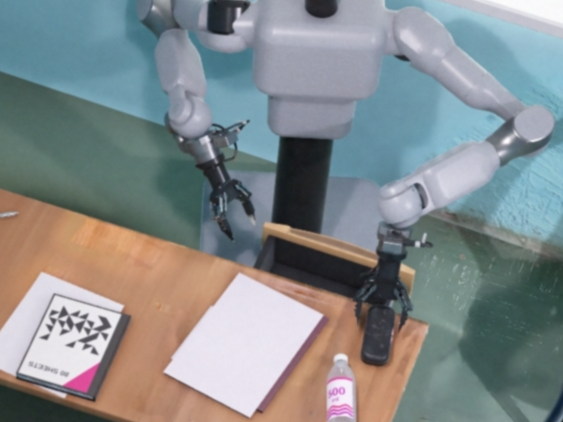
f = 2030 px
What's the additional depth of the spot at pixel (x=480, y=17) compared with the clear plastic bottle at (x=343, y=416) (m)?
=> 0.73
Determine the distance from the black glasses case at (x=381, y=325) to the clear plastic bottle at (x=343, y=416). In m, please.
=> 0.28
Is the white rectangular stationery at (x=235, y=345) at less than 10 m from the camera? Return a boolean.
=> true
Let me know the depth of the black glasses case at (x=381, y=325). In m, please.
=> 4.48
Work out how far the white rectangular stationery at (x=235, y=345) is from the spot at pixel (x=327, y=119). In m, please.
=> 0.60
